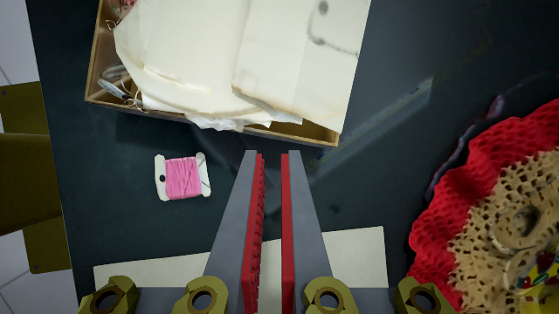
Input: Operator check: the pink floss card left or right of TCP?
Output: left
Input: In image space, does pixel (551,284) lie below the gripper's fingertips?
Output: yes
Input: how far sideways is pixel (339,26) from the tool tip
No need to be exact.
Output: 4 cm to the right
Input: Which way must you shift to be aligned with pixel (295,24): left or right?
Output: right
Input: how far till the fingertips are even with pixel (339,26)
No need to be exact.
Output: roughly 9 cm
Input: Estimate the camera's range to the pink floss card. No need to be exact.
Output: roughly 21 cm
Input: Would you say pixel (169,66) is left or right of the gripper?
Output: left
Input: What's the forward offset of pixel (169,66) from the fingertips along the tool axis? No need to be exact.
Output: roughly 7 cm
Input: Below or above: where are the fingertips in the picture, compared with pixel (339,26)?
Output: below
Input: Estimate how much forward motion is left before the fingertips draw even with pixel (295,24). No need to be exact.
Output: roughly 8 cm
